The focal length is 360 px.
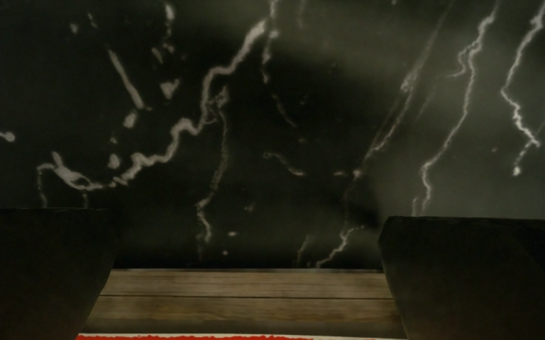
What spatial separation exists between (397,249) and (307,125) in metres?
0.04

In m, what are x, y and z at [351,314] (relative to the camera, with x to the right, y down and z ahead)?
(0.023, 0.041, 0.103)

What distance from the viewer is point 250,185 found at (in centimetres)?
11.2

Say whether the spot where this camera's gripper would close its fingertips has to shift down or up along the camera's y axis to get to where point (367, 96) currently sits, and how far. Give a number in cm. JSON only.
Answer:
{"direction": "up", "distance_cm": 3.1}

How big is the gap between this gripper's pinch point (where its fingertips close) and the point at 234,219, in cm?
1.4

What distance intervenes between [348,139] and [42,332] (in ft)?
0.29

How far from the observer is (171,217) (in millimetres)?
116

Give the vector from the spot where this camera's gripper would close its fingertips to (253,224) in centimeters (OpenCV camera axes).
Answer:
(0.1, 0.7, 1.3)

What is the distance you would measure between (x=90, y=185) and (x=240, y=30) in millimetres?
67

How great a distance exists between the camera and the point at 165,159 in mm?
110

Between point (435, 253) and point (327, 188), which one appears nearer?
point (435, 253)

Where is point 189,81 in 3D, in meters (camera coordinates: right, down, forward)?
(-0.024, -0.025, 0.102)

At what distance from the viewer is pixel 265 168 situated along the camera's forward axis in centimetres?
11.0

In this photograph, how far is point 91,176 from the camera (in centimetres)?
11.2

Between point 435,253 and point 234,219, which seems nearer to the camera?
point 435,253

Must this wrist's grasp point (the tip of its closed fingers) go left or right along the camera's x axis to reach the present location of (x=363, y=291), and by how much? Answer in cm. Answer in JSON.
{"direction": "right", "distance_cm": 3.5}

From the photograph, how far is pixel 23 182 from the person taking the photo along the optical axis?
4.45 inches

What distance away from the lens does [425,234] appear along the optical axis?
0.255ft

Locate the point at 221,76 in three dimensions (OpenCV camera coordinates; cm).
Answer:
(-1.4, -2.7, 10.2)

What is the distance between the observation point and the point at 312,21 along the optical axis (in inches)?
3.81

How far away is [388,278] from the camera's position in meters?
0.10

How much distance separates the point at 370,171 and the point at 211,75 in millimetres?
55

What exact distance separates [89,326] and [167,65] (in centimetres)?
7.9

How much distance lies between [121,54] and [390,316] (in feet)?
0.35
